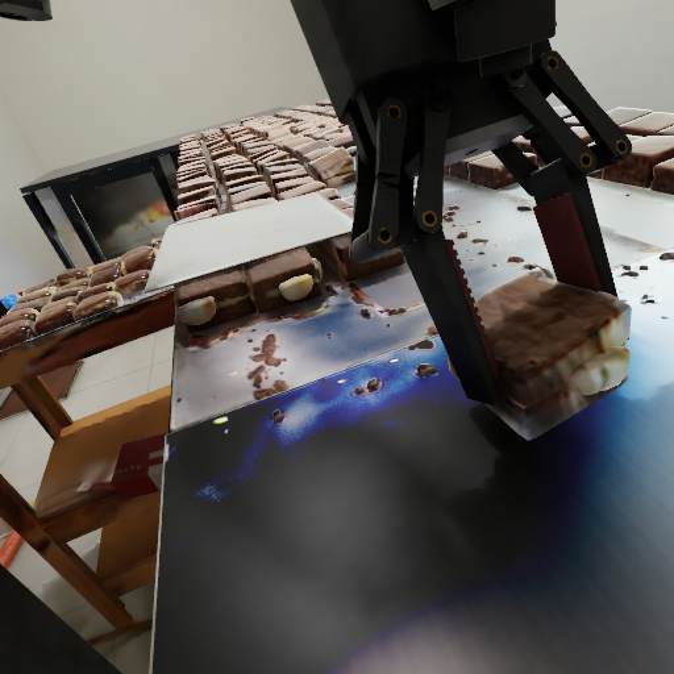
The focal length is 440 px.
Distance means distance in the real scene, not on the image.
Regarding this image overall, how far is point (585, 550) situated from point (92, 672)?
503mm

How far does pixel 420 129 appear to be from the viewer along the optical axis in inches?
6.74

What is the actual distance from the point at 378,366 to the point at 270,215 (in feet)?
0.990

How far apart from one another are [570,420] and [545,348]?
0.055 m

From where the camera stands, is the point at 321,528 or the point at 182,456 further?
the point at 182,456

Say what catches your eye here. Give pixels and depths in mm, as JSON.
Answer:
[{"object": "wrapped brownie", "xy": [95, 304], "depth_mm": 733}]

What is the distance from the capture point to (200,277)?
15.32 inches

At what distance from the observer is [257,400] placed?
285 millimetres

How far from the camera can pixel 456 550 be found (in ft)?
0.563

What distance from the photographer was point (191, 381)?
0.322 m

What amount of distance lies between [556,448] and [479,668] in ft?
0.321

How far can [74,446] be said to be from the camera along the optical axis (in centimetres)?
107.2

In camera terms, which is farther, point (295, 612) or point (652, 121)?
point (652, 121)

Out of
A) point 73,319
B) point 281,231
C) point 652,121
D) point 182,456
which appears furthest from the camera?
point 73,319

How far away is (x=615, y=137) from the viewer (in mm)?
188

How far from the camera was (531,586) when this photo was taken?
0.510ft

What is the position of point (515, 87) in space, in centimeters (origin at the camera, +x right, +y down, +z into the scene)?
(7.1, -9.9, 17.5)

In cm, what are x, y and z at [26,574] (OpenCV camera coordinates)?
(-88.7, 68.0, 126.6)
